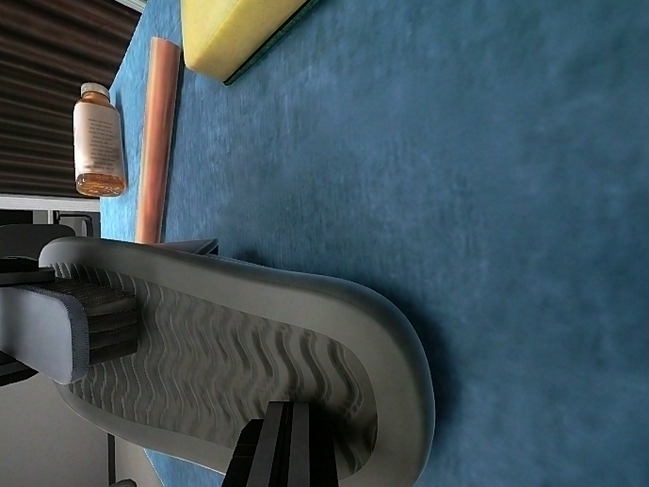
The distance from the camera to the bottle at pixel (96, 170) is 15.4 in.
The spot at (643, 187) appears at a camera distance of 2.7 in.
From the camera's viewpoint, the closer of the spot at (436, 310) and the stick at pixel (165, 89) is the spot at (436, 310).
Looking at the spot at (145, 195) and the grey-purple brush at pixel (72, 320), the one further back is the spot at (145, 195).
